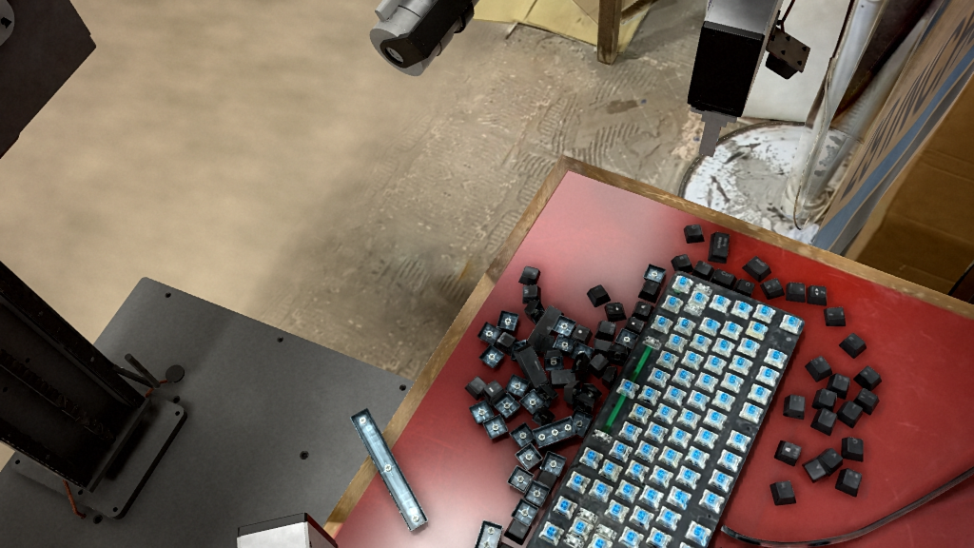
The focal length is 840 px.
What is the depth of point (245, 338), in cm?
126.2
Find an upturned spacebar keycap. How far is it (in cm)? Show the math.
Position in the image: (367, 425)
Endpoints: (358, 412), (419, 526)
Size in the image = √((419 − 358)² + (526 − 412)²) = 129 px
Actual size ≈ 11.8 cm
Depth = focal length × actual size / size in the image = 840 × 11.8 / 129 = 76.8 cm
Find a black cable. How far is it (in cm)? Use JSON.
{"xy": [730, 532], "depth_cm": 67.0}
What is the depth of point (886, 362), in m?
0.751
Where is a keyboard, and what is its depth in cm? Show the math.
Position in the image: (664, 447)
Endpoints: (604, 400), (738, 472)
Size in the image = √((738 − 604)² + (472 − 400)²) = 152 px
Actual size ≈ 12.6 cm
Depth = focal length × actual size / size in the image = 840 × 12.6 / 152 = 69.6 cm
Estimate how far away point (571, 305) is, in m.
0.805
